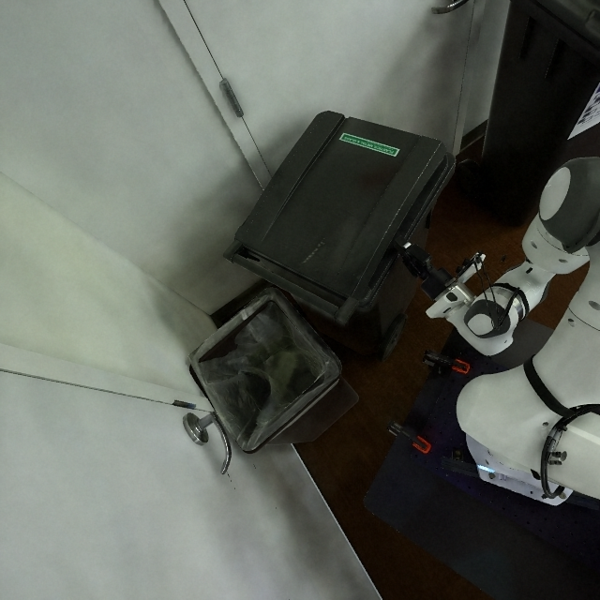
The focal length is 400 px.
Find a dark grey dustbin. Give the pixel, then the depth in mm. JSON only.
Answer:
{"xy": [343, 184], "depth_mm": 1128}

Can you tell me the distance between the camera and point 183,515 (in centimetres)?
74.3

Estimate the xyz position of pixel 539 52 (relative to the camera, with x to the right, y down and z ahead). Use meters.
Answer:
(0.716, -0.741, 1.187)

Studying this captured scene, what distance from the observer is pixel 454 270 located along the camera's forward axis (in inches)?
74.68

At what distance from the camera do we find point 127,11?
878mm

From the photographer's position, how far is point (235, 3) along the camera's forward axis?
0.973m

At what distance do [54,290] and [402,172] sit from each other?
89.8 cm

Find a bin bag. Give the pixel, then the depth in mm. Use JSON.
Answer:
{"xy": [240, 397], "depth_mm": 1283}

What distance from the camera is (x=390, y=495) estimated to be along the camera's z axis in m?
0.942

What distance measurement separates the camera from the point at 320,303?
1033 millimetres

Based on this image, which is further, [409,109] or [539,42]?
[409,109]

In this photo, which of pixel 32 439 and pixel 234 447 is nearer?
pixel 32 439

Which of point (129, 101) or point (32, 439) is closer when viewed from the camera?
point (32, 439)

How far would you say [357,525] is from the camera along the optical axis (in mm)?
1627

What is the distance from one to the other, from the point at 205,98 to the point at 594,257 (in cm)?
104.1

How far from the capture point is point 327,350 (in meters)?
1.173

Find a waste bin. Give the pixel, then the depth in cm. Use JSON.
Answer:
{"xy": [340, 397], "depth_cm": 145.1}

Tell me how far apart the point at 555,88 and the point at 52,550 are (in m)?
1.598

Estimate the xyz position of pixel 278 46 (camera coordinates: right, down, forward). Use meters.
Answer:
(-0.059, -0.713, 1.117)

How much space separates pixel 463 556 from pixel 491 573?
5.9 cm
